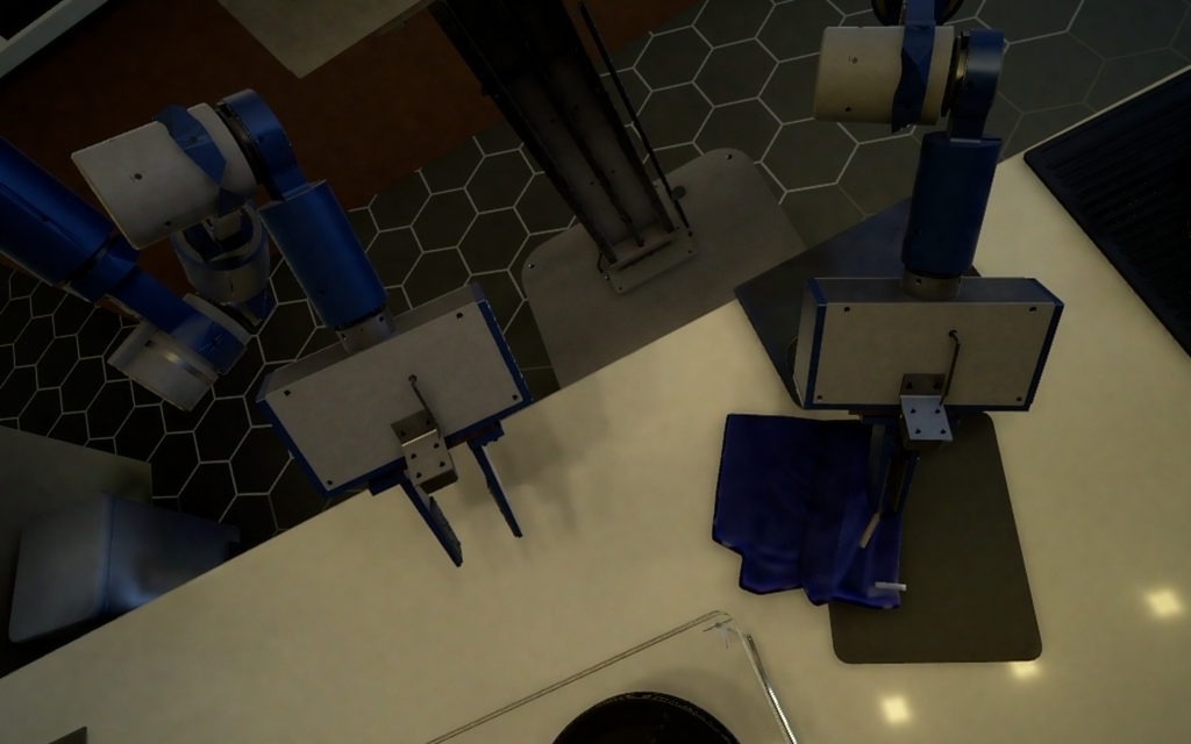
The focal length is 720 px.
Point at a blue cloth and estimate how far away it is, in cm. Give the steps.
Position in the image: (793, 520)
Endpoints: (807, 595), (815, 418)
Apparent size = √((815 - 807)² + (595 - 418)²) = 177 px
Real size ≈ 15.2 cm
Depth = focal length × real size / apparent size = 720 × 15.2 / 177 = 61.8 cm
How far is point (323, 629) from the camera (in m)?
0.764
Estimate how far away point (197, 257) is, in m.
0.480
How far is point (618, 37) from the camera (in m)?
2.073
